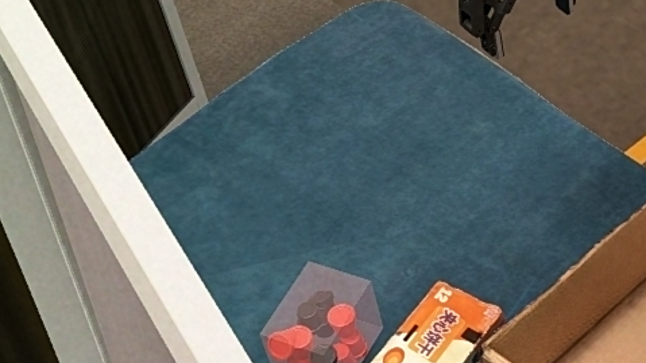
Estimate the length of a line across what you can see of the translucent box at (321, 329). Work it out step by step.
Actual size ≈ 11.3 cm
Endpoints: (280, 303), (365, 356)
Size in the image = sqrt((365 - 280)^2 + (356 - 303)^2) = 100 px
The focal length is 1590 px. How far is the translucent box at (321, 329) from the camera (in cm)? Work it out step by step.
Distance from the camera = focal length * actual size / size in the image = 1590 * 11.3 / 100 = 179.7 cm
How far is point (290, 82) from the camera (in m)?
2.033
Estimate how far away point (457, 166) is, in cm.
192.8
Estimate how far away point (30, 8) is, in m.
0.614
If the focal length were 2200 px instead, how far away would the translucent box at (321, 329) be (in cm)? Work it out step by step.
Distance from the camera = focal length * actual size / size in the image = 2200 * 11.3 / 100 = 248.6 cm
